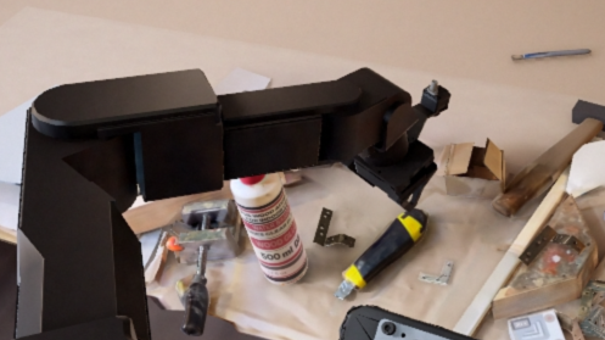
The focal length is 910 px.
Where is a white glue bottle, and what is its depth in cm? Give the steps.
Position in the image: (256, 206)
Endpoints: (248, 236), (294, 220)
Size in pixels = sqrt((294 - 248)^2 + (236 - 220)^2) = 49 px
Physical size: about 6.1 cm
Distance from the camera = focal length * physical size / size in pixels = 910 * 6.1 / 49 = 113.3 cm
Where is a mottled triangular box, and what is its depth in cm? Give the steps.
Position in the image: (566, 283)
Endpoints: (534, 258), (582, 292)
Size in pixels = sqrt((582 - 534)^2 + (292 - 258)^2) = 59 px
Physical size: about 7.0 cm
Distance from the camera = focal length * physical size / size in pixels = 910 * 7.0 / 59 = 108.0 cm
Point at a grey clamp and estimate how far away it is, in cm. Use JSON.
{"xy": [203, 238], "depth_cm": 122.6}
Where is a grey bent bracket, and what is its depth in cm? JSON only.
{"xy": [319, 239], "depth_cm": 124.2}
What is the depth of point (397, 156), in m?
1.024
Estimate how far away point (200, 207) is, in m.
1.272
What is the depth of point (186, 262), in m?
1.255
